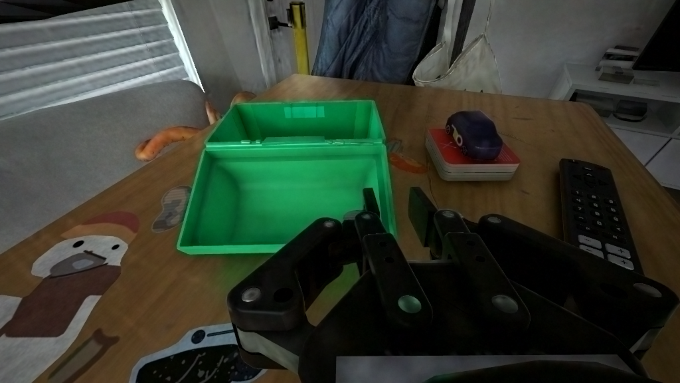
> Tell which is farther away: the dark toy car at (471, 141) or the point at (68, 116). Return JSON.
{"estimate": "point at (68, 116)"}
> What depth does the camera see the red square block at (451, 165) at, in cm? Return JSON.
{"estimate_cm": 23.6}
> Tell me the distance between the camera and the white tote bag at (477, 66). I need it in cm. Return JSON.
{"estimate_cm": 49.1}
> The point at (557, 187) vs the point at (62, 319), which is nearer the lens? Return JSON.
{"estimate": "point at (62, 319)"}
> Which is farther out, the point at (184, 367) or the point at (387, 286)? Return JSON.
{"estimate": "point at (184, 367)"}
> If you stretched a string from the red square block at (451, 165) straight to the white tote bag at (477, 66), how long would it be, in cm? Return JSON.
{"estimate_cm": 37.5}
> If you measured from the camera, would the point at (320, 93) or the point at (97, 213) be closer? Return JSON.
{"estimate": "point at (97, 213)"}
